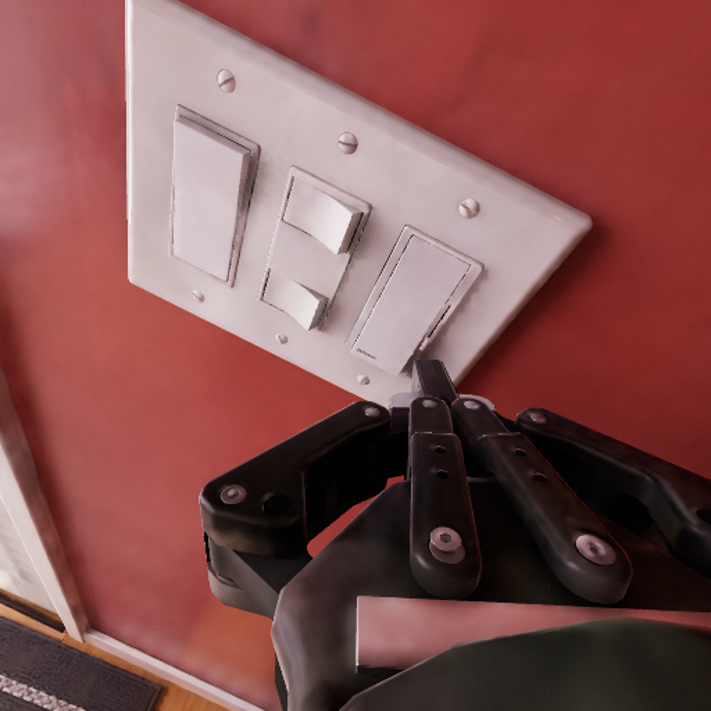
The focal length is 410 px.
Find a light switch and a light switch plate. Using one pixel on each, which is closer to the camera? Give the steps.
Light switch: at (414, 300), depth ≈ 16.4 cm
Light switch plate: at (465, 214), depth ≈ 14.1 cm
Depths: 14.1 < 16.4
Closer: light switch plate
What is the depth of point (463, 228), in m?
0.145
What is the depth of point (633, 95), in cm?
11.6
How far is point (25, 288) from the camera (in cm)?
24.7
